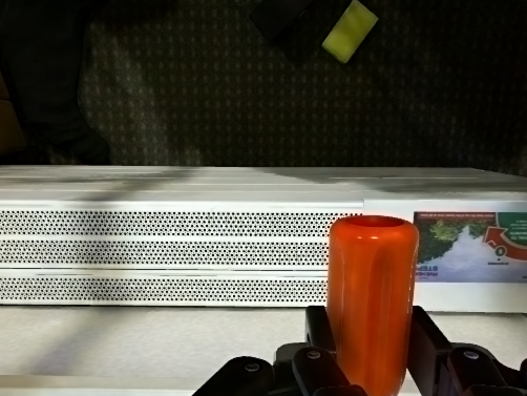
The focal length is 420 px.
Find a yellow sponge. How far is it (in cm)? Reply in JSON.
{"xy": [342, 34], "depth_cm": 92.6}
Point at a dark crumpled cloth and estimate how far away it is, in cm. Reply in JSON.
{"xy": [50, 12], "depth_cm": 88.0}
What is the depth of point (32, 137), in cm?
100.4
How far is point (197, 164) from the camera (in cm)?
102.6
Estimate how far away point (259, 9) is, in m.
0.87
